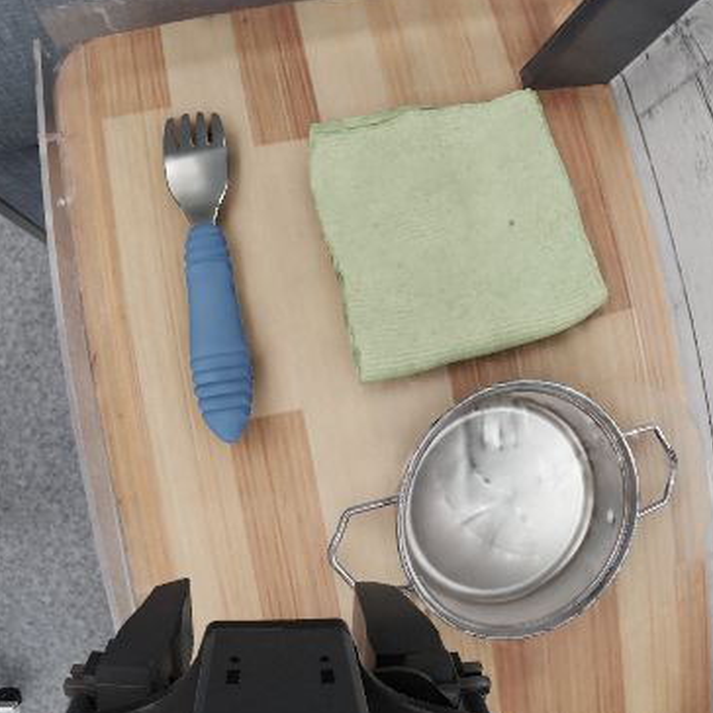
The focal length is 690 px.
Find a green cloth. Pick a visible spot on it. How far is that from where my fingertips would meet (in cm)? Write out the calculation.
Where the fingertips would meet: at (272, 615), depth ≈ 18.5 cm
Green cloth: at (498, 220), depth ≈ 26.7 cm
Forward = object depth - fingertip depth = 26.7 - 18.5 = 8.2 cm
Right of the fingertips ≈ 9.0 cm
Down from the fingertips ≈ -12.0 cm
Distance = √(forward² + right² + down²) = √(8.2² + 9.0² + (-12.0)²) = 17.1 cm
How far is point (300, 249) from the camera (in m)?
0.28
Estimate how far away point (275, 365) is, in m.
0.27
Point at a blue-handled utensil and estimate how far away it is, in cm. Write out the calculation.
Pixel: (222, 324)
Edge pixels: (194, 145), (228, 444)
Size in the image = √((228 - 194)² + (444 - 145)²) = 301 px
Actual size ≈ 11.6 cm
Depth = focal length × actual size / size in the image = 690 × 11.6 / 301 = 26.6 cm
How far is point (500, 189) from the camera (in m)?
0.27
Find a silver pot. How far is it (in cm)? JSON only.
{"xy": [518, 547], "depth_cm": 25.4}
